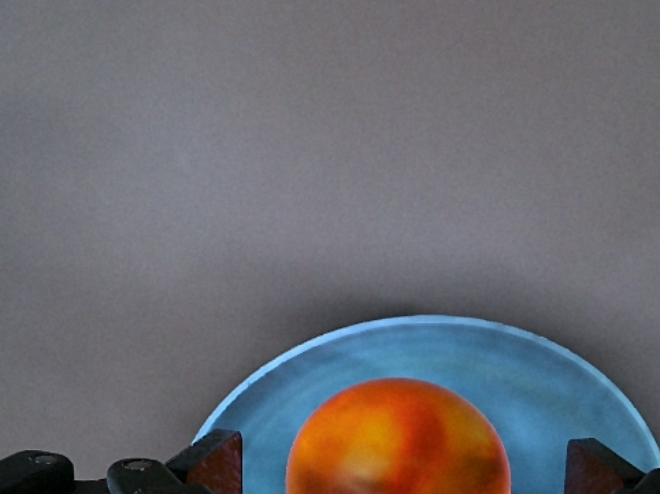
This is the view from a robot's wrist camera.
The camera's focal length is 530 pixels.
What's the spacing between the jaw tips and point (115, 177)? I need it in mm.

174 millimeters

